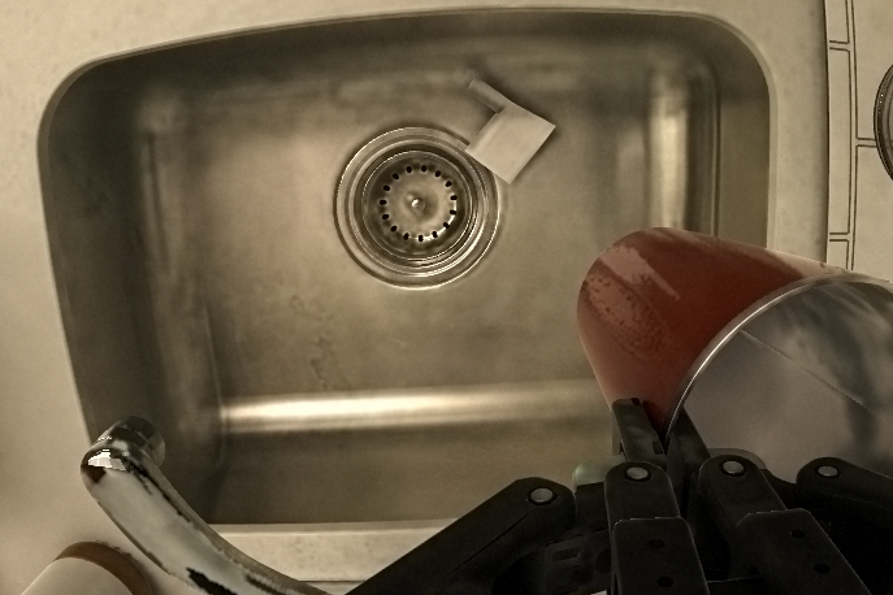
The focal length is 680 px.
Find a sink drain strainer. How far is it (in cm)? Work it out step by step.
Position in the image: (423, 226)
Endpoints: (417, 149), (417, 261)
Size in the image = 261 - 149 = 112 px
Real size ≈ 8.0 cm
Distance from the camera = focal length · real size / size in the image = 680 · 8.0 / 112 = 48.6 cm
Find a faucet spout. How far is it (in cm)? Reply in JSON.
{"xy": [128, 485], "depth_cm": 18.8}
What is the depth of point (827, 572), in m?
0.085
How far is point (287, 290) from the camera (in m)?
0.471
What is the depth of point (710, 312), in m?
0.152
